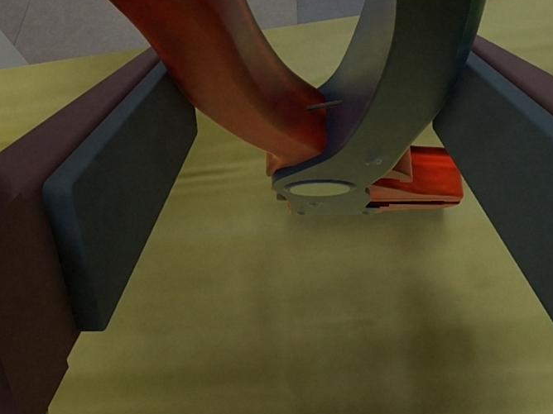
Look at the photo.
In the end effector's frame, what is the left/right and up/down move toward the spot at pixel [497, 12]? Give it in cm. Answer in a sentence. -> To center the spot at pixel [497, 12] on the tool axis, the gripper moves 11.1 centimeters right and 1.8 centimeters down.
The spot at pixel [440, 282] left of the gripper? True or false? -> False.
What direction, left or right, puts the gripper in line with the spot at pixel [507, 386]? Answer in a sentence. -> From the hand's current position, the spot at pixel [507, 386] is to the right.
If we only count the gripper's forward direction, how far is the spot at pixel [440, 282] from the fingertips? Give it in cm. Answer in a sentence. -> Moving straight along its axis, the tool tip reaches the level of the spot at pixel [440, 282] after 7.3 centimeters.
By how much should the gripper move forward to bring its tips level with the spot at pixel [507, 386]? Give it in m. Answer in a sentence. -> Projected onto the approach axis, the distance from the fingertips to the spot at pixel [507, 386] comes to 0.039 meters.
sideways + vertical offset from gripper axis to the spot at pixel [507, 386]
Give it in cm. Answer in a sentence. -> The in-plane displacement from the gripper axis to the spot at pixel [507, 386] amounts to 7.8 centimeters right and 13.1 centimeters down.
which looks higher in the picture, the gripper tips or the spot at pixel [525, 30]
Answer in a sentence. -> The spot at pixel [525, 30] is higher in the picture.
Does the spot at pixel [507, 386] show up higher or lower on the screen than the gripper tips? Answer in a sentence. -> The spot at pixel [507, 386] is lower in the photo.
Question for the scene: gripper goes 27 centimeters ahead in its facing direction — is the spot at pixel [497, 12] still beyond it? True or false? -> False.
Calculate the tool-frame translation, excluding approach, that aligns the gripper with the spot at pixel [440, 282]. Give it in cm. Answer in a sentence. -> In the end effector's frame, pointing the fingers straight at the spot at pixel [440, 282] calls for a shift of 5.9 centimeters right and 11.1 centimeters down.
